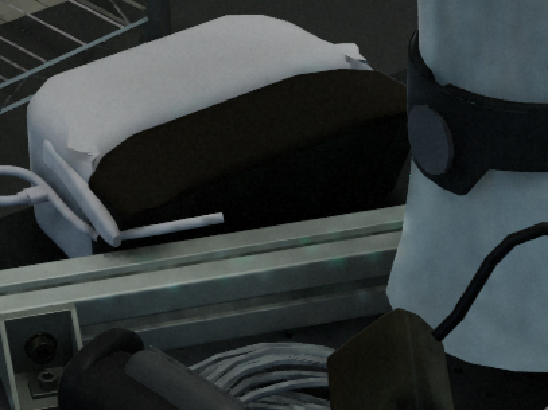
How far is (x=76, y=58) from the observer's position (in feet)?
10.793

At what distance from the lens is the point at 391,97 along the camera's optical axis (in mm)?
1645

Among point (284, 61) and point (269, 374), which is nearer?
point (269, 374)

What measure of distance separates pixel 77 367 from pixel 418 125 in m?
0.203

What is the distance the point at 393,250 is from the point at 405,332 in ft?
1.680

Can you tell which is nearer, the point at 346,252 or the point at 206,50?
the point at 346,252

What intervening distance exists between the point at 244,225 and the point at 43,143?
0.116 m

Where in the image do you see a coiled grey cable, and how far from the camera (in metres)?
[263,399], 1.506 metres

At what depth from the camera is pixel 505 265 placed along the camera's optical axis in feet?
4.754

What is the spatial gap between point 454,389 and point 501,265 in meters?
0.104

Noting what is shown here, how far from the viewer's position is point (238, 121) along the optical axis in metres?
1.626

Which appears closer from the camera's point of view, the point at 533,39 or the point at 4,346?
the point at 533,39

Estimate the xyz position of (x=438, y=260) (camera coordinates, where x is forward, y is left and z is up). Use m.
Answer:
(1.470, -0.079, -0.026)

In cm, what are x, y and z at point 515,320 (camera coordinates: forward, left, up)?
(145.9, -11.5, -5.5)

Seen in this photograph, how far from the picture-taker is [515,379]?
60.48 inches

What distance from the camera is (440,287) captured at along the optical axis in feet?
4.836

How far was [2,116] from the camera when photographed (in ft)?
10.461

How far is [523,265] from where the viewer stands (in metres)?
1.446
